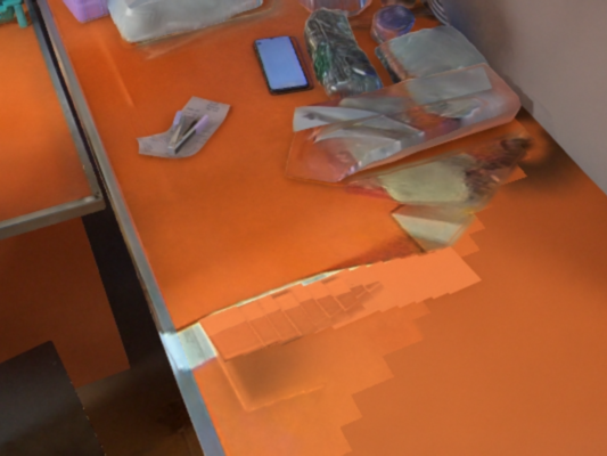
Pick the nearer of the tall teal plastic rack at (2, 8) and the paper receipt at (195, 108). paper receipt
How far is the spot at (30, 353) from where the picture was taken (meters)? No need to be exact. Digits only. 1.5
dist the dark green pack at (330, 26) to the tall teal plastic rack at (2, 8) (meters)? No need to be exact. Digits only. 0.8
